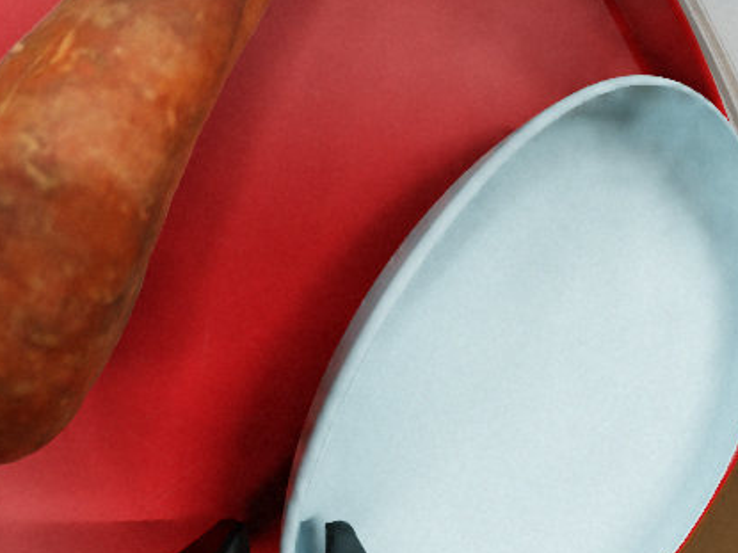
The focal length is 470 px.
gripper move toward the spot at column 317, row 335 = Right 0.006 m, then up 0.043 m, then forward 0.010 m.
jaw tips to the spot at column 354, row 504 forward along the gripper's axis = 0.009 m.
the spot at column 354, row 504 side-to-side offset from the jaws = Right 0.014 m.
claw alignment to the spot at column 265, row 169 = Left 0.002 m, then up 0.073 m.
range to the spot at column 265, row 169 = 0.080 m.
